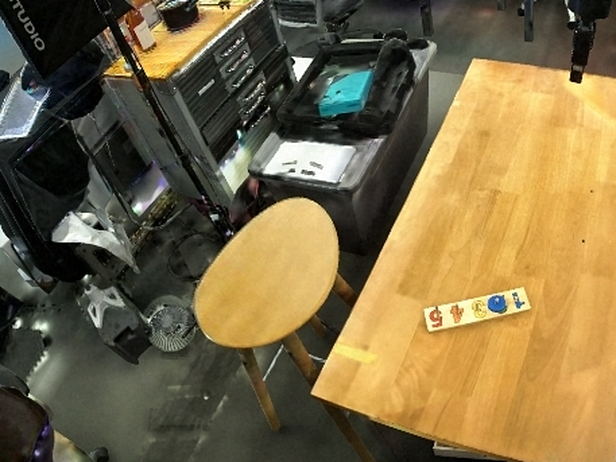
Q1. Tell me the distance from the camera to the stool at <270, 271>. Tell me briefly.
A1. 45.7 inches, roughly.

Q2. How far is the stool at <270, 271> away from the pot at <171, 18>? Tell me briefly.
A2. Somewhere around 50.3 inches.

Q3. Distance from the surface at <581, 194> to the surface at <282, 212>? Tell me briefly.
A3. Straight line: 29.1 inches.

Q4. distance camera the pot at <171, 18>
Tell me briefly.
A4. Roughly 73.4 inches from the viewpoint.

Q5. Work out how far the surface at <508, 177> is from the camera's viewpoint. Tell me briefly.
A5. Estimated at 46.2 inches.

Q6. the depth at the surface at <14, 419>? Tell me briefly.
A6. Somewhere near 42.5 inches.

